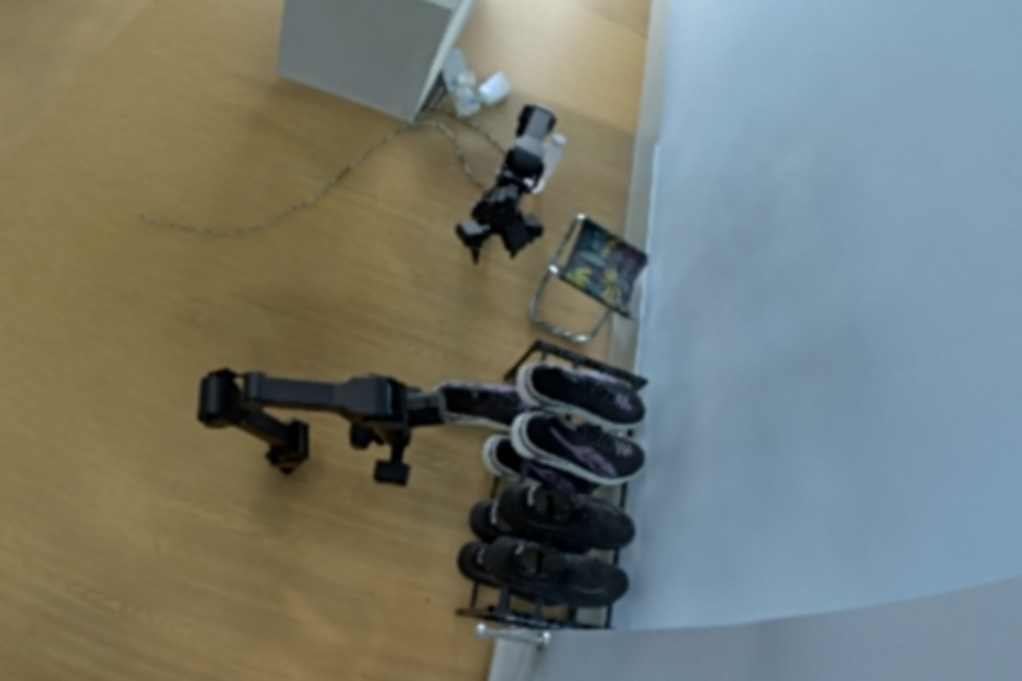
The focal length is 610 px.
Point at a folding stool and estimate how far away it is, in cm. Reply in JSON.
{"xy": [611, 270], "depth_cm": 146.4}
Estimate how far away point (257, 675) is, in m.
0.97
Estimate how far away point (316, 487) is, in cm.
117.5
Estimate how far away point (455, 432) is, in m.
1.35
